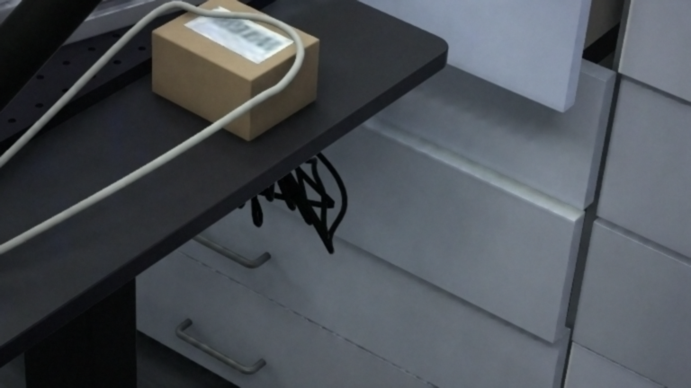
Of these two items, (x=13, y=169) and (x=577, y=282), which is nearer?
(x=13, y=169)

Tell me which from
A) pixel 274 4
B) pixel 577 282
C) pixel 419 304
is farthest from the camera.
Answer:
pixel 419 304

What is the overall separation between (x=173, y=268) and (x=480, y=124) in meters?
0.486

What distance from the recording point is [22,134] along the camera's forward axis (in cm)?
118.9

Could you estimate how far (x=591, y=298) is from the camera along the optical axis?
153.8 centimetres

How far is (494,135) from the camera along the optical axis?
4.997ft

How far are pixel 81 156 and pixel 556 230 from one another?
0.486 m

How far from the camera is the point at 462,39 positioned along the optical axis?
1403 mm

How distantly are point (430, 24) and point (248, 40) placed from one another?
23.8cm

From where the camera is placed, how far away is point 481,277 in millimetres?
1592

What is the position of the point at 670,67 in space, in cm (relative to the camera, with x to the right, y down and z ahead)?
(25.2, -9.8, 137.3)

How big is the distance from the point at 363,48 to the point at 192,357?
2.298ft

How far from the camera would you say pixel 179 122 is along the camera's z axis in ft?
4.027

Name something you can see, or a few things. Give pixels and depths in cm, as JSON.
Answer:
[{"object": "white cable", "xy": [3, 159], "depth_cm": 114.9}]

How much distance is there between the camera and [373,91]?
4.181 feet

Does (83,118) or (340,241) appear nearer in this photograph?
(83,118)

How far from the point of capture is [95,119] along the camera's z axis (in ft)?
4.016

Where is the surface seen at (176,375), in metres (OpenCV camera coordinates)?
(-0.198, 0.214, 2.084)
